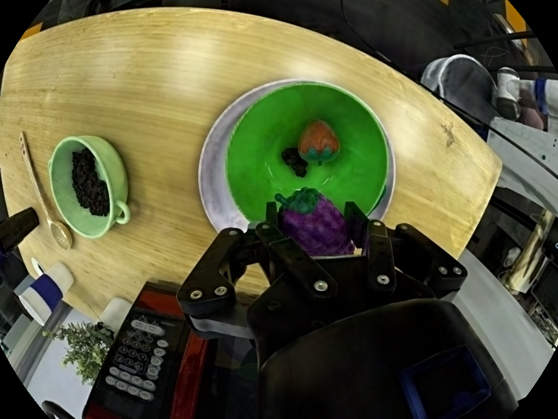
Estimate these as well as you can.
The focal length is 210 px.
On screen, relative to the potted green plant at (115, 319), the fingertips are higher.
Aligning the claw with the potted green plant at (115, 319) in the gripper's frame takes 36.0 cm left and 26.1 cm down.
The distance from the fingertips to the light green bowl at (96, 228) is 33.0 cm.
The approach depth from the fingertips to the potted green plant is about 3.8 cm.
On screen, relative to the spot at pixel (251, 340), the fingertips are higher.
